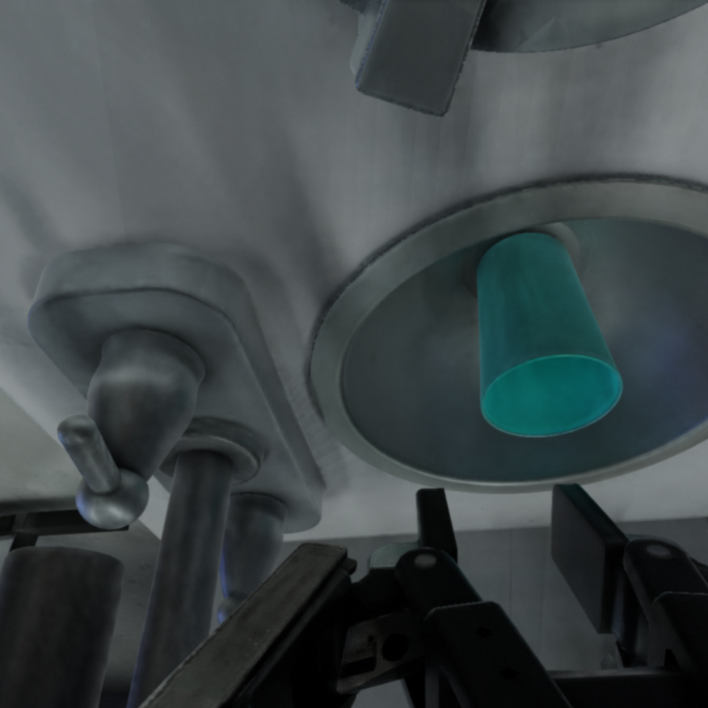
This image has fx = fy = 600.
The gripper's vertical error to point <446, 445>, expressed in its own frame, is 1.4 centimeters down.
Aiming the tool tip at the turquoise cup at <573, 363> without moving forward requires 4.5 centimeters to the right and 2.8 centimeters up.
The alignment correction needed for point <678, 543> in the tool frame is 12.0 centimeters to the right and 7.4 centimeters down.
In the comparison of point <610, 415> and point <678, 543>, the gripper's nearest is point <610, 415>.
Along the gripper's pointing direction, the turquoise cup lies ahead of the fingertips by 8.0 centimeters.
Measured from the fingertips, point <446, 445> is 10.7 centimeters away.
